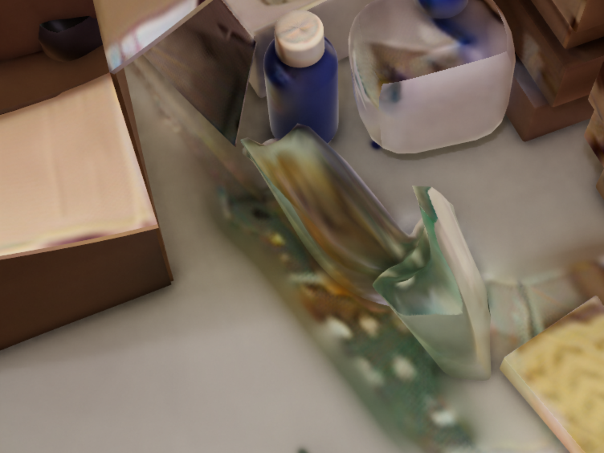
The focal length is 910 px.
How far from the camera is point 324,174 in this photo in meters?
0.737

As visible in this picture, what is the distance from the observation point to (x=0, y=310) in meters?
0.661

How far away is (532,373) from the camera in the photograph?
2.236 feet

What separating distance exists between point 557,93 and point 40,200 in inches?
18.13

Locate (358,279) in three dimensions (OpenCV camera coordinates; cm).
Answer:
(4.6, 4.3, 73.5)

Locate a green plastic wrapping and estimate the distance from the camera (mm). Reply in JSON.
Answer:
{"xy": [435, 288], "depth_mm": 671}

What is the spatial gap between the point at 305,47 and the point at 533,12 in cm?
19.4

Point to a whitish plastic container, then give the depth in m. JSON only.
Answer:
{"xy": [416, 55], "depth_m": 0.688}

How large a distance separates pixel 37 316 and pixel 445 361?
1.035 feet

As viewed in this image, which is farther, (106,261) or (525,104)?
(525,104)

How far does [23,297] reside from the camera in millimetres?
656

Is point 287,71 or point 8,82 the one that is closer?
point 287,71

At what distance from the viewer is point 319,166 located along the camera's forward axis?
0.737 metres

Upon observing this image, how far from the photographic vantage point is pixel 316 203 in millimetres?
739

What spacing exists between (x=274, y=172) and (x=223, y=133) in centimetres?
7.2

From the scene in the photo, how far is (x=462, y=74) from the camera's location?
0.695 m

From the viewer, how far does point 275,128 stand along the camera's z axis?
2.627 ft

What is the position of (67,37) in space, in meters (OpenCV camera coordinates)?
(-0.219, -0.177, 0.851)

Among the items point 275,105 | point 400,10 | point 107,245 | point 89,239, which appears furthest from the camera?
point 275,105
